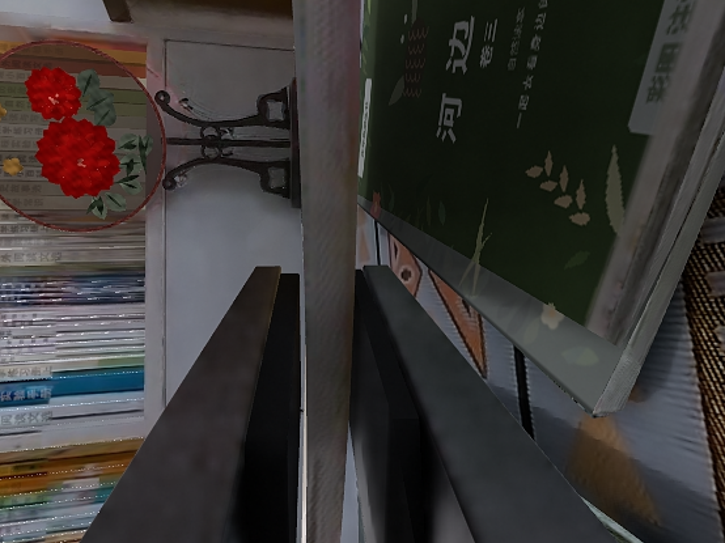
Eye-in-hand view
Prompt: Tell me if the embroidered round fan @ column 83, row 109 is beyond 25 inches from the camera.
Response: No.

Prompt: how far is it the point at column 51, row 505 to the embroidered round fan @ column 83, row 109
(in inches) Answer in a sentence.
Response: My estimate is 17.8 inches.

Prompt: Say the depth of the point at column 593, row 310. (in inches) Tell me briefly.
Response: 4.4 inches, roughly.

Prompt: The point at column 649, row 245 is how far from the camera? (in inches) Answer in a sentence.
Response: It's about 3.8 inches away.

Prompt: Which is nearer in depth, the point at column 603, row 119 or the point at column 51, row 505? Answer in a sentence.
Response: The point at column 603, row 119 is closest.

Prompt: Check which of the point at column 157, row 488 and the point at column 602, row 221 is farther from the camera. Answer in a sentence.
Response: It would be the point at column 602, row 221.

